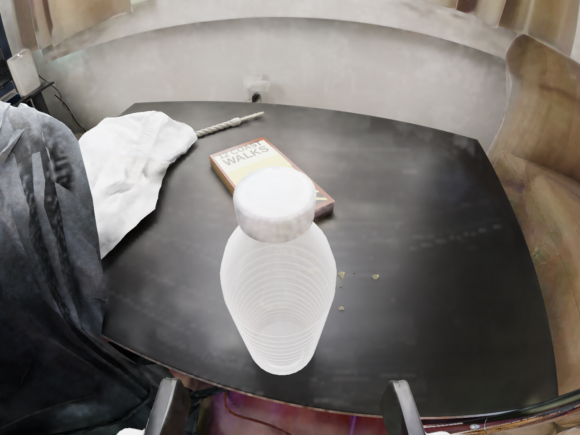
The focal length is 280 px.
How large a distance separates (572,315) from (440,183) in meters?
0.331

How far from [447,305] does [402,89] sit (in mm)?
839

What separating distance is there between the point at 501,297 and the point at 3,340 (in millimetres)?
612

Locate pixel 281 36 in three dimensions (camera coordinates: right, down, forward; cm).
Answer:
(-2.8, -61.1, 79.4)

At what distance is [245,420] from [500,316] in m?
0.583

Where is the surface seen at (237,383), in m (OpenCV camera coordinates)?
(-0.048, 0.152, 0.219)

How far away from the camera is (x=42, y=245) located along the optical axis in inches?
7.25

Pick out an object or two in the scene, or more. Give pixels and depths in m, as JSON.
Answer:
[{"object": "water bottle", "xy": [302, 282], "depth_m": 0.107}, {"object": "twisted rope", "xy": [233, 123], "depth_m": 0.516}]

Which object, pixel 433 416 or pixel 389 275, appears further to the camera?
pixel 389 275

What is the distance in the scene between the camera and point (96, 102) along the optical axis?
41.93 inches

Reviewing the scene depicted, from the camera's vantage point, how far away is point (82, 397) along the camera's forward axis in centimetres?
29.7

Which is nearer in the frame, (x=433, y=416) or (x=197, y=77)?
(x=433, y=416)

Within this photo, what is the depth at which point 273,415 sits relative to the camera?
0.540m

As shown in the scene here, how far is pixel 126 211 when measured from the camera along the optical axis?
0.329m

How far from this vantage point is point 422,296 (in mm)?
277

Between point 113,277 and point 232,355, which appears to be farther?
point 113,277

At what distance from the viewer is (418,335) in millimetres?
247

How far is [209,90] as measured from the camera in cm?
98.6
